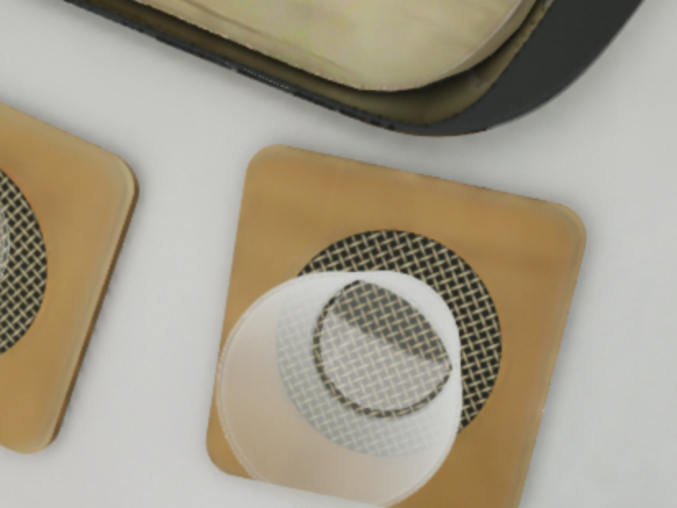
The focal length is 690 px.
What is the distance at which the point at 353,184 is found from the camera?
30.6 cm

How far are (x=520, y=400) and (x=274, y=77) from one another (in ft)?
0.548

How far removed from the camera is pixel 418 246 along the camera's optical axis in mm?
300

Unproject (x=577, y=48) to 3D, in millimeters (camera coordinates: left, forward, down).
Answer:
(-86, 254, -69)

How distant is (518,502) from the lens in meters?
0.290

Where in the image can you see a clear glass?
(331, 377)

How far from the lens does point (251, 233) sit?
31.4 cm

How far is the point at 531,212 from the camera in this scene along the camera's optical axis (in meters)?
0.292

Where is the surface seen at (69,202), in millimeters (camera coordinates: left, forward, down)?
(115, 330, -17)

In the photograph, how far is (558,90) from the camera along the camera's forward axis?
0.254 metres

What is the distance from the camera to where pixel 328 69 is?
0.310 m

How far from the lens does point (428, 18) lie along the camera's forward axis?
302 millimetres
